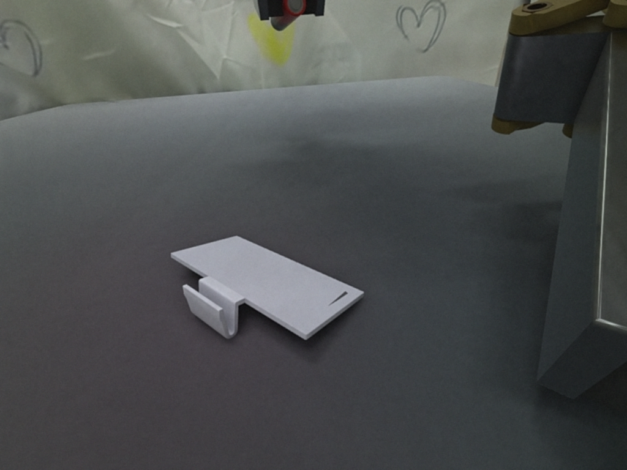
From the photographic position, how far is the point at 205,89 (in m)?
0.477

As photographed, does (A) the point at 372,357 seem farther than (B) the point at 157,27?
No

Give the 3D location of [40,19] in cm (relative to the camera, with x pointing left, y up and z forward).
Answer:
(36.0, 28.5, 39.9)

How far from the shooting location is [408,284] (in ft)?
0.262

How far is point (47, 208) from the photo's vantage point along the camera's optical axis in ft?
0.448

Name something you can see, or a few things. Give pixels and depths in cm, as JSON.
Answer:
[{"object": "white battery cover", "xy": [289, 306], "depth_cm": 6.6}]

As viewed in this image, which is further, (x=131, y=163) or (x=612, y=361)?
(x=131, y=163)

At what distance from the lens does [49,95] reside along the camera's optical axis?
1.481 feet

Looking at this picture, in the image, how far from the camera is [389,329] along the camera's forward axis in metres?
0.068

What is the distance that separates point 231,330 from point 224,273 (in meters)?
0.015

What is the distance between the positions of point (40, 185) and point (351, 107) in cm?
25.0

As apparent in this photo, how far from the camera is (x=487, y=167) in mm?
144

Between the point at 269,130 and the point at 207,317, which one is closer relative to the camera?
the point at 207,317

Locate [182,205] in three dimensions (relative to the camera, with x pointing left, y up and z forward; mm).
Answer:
(57, 13, 131)

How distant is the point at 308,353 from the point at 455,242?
2.34 inches

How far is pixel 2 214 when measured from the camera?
0.442ft

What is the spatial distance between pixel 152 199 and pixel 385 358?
0.124 m

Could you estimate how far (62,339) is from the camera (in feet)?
0.235
